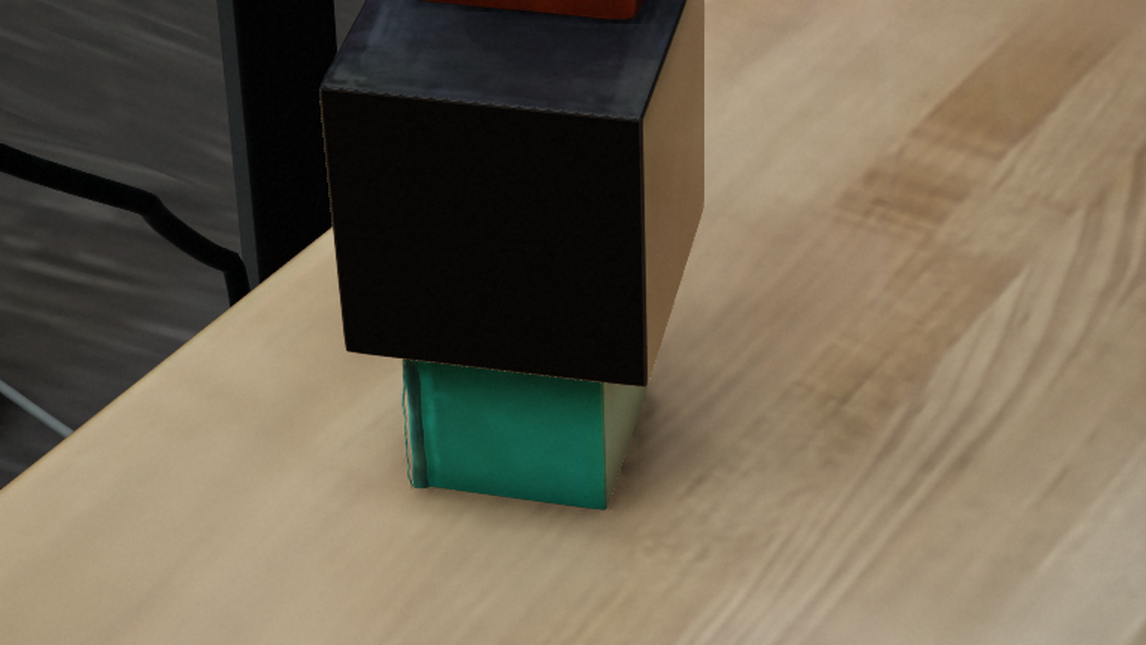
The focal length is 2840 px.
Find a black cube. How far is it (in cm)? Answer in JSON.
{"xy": [587, 199], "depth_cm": 56.6}
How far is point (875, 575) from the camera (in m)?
0.612
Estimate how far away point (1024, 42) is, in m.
0.777
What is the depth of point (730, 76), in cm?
76.8
